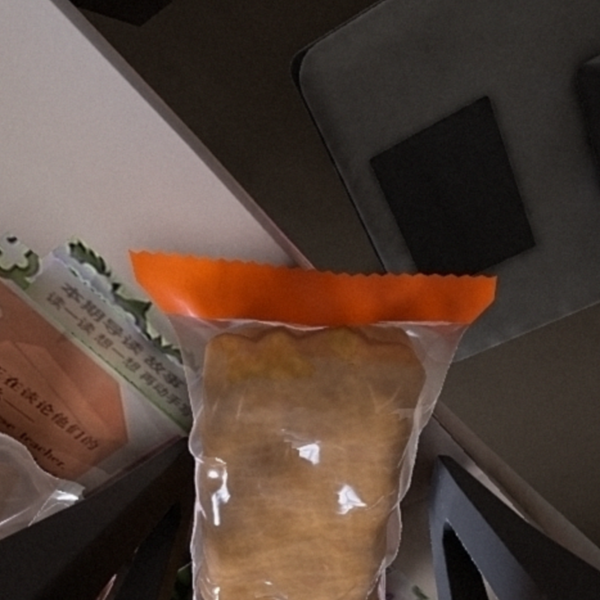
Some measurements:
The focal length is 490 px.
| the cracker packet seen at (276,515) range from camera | 89 millimetres |
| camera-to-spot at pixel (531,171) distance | 618 millimetres |
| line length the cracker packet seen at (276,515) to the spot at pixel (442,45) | 600 millimetres |
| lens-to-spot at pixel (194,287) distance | 83 millimetres |
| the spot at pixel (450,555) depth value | 96 millimetres |
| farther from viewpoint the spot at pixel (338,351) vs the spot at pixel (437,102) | the spot at pixel (437,102) |
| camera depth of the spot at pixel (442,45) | 572 millimetres |
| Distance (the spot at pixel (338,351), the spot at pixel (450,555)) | 52 millimetres |
